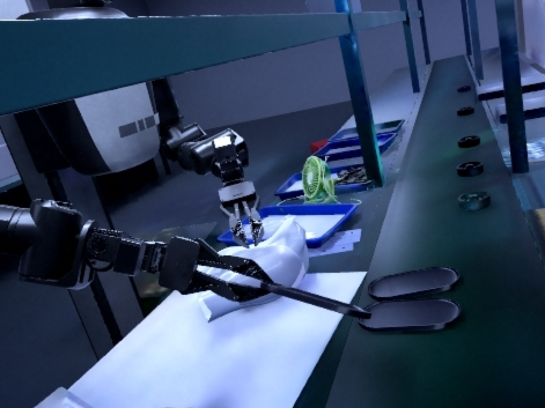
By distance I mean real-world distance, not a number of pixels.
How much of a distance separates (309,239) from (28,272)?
26.40 inches

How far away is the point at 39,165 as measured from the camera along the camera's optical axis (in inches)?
46.97

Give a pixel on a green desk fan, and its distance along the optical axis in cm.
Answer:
[312, 168], 154.5 cm

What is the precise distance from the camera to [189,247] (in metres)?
0.78

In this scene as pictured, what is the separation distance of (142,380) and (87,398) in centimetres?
9.8

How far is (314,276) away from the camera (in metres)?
1.12

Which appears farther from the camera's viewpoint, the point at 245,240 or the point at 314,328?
the point at 245,240

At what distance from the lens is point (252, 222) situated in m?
1.07

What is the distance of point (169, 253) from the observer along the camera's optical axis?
77.8 centimetres

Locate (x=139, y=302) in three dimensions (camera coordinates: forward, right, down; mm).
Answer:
(1447, -379, 281)

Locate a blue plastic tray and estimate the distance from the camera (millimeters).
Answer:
[272, 209], 1585 millimeters

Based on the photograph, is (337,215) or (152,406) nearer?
(152,406)

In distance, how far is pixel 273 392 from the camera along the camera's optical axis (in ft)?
2.52

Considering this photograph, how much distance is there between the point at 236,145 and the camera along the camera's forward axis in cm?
122.8

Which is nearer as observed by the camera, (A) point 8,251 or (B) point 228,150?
(A) point 8,251

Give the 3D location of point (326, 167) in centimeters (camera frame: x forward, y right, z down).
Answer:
(151.5, 16.4, -11.1)

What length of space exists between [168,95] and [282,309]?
0.72 meters

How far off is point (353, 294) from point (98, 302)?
68.8 cm

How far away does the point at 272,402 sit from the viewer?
2.443 ft
